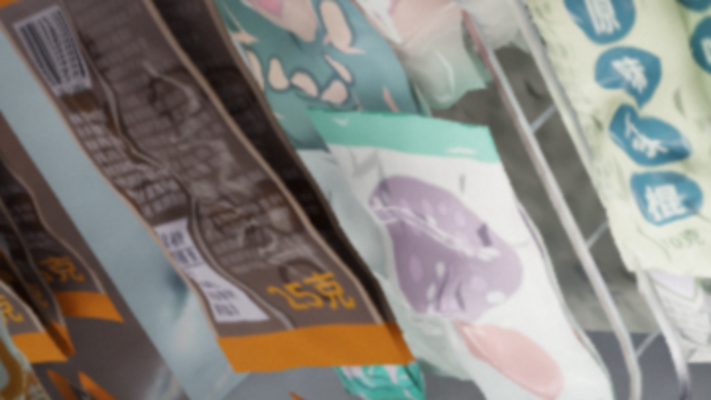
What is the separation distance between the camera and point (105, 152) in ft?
1.103

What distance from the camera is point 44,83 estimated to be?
1.110 feet

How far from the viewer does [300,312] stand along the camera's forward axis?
325mm

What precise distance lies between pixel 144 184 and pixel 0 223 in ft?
0.326

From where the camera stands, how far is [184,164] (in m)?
0.302

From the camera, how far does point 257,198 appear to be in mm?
303

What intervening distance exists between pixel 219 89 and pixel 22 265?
0.149 metres

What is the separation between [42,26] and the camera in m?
0.324

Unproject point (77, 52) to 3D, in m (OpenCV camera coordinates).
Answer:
(-0.060, -0.032, 0.315)

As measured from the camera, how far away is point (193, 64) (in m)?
0.298

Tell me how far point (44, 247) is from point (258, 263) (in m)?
0.127

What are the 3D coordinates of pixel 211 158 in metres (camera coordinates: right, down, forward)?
(-0.030, -0.009, 0.300)

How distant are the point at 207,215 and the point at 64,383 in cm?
20.0

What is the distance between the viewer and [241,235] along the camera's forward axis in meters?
0.313

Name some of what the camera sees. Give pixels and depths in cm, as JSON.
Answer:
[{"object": "snack packet", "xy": [217, 188], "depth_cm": 30.5}]
